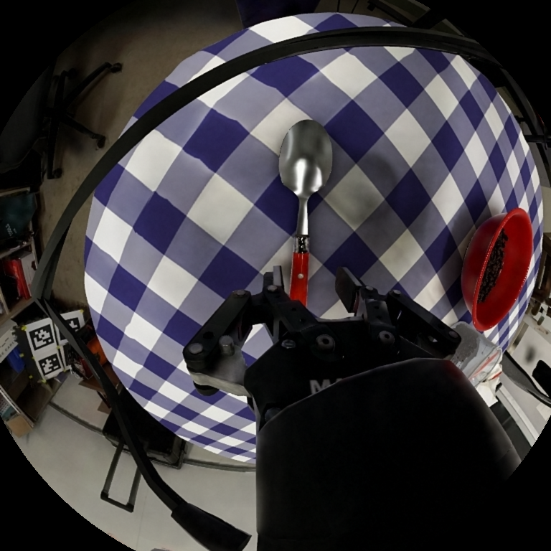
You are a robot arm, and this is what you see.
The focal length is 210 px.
Give the two-axis move, ignoring depth, that centers the gripper on the spot at pixel <181, 254>.
=> left by 0.110 meters; up by 0.016 meters
Forward distance along the gripper's axis, fingertips to the spoon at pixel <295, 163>?
=> about 0.015 meters
how much to nudge the hand left or right for the spoon
=> left by 0.010 meters
Should the TCP slide left or right to align with the spot at pixel <165, 346>?
=> left
What's the left-right separation from the fingertips to the spot at pixel <166, 335>?
=> left by 0.150 meters
What is the forward (approach-axis) distance from the jaw tips to the spot at pixel <181, 254>?
=> about 0.015 meters
